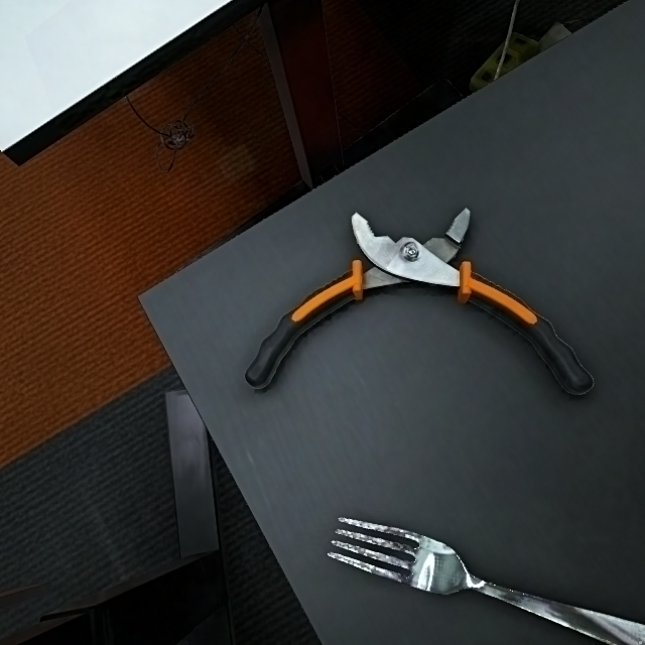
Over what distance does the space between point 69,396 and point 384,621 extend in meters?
0.953

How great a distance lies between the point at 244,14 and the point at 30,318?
2.747ft

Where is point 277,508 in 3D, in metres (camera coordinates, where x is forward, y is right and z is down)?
(0.319, -0.024, 0.099)

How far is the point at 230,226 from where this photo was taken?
1.164 m

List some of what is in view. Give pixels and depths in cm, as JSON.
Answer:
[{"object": "pliers", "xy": [410, 267], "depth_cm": 33.1}, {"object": "silver utensil", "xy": [432, 554], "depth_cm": 30.2}]

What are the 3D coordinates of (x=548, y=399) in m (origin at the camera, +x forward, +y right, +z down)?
(0.319, 0.121, 0.041)

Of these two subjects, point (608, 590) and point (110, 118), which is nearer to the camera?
point (608, 590)

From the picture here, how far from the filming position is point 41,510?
3.481 ft

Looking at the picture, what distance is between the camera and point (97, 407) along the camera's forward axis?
3.604 feet

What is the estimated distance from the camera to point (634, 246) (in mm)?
335

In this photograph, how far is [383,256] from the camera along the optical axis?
1.100 feet

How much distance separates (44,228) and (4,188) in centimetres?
13.6

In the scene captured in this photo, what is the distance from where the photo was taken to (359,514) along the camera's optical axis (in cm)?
31.4

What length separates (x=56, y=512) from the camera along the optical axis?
1057mm

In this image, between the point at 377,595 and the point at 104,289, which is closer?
the point at 377,595

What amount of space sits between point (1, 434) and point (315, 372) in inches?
38.81

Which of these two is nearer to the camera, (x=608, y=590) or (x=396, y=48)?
(x=608, y=590)

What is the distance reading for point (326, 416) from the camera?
328 millimetres
